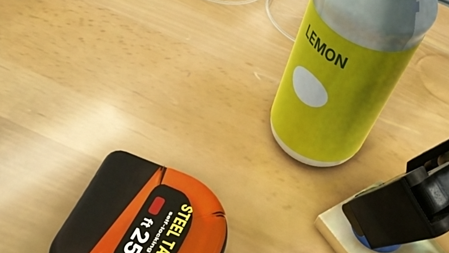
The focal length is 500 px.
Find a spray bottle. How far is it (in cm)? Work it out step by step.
Position in the image: (334, 46)
Endpoints: (305, 12), (416, 50)
Apparent size = √((416 − 305)² + (50 − 12)²) = 117 px
Physical size ≈ 6.4 cm
Depth = focal length × physical size / apparent size = 500 × 6.4 / 117 = 27.4 cm
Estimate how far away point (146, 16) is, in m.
0.40
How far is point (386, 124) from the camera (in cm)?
39.1
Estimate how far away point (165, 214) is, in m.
0.25
